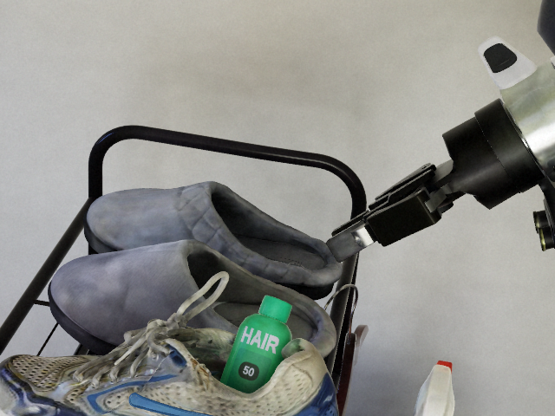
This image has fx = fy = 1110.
The extra depth of the black shoe rack at (110, 140) over the point at (86, 270) is 18.1 cm.
Looking through the camera, the point at (473, 407) is about 162.5 cm away.
Along the camera's viewing axis, the wooden clothes hanger at (349, 356) is 111.7 cm out.
For the point at (186, 72) versus the point at (345, 328), closer to the camera is the point at (345, 328).
Between the point at (473, 407) and the black shoe rack at (110, 140), the distance is 74.7 cm.
The scene depth at the point at (127, 328) is 95.5 cm.
Measured in 3D, the distance from the wooden clothes hanger at (349, 356) to the point at (186, 72) is 51.1 cm.
Out of the point at (3, 46) and the point at (205, 295), closest to the camera is the point at (205, 295).
